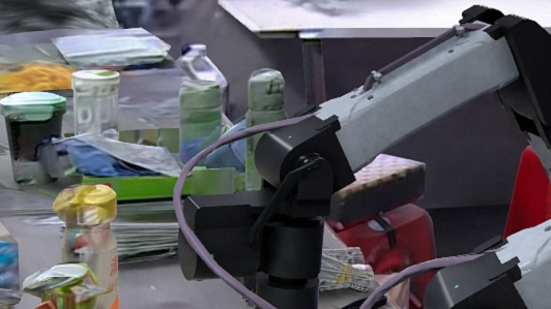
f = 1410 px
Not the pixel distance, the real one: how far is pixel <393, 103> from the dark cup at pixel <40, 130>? Pixel <393, 103> and the dark cup at pixel <40, 130> are 1.08 m apart.
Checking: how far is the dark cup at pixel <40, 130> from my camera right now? Looking through the camera, the dark cup at pixel <40, 130> is about 2.22 m away.
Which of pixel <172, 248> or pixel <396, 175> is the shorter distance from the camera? Between pixel <172, 248> and pixel <396, 175>, the one more in the foreground is pixel <172, 248>.
